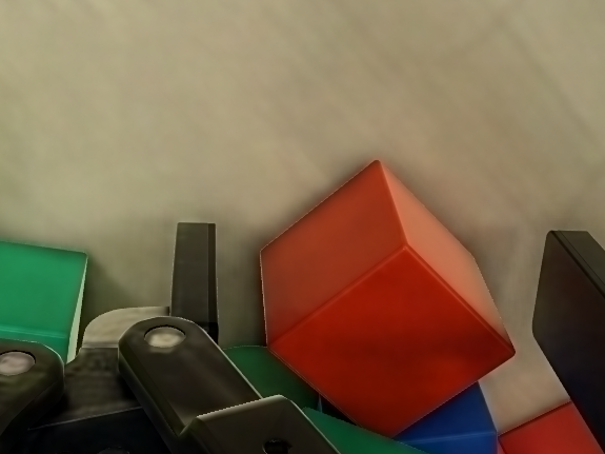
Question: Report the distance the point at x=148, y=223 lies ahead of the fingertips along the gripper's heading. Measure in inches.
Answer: 0.3 in.

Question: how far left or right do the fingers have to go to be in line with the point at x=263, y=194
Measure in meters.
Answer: 0.020 m to the left.

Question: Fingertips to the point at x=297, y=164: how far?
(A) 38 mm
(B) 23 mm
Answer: B

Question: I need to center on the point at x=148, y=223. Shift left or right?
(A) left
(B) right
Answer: A

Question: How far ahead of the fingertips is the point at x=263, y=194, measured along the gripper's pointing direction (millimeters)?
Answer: 6 mm.

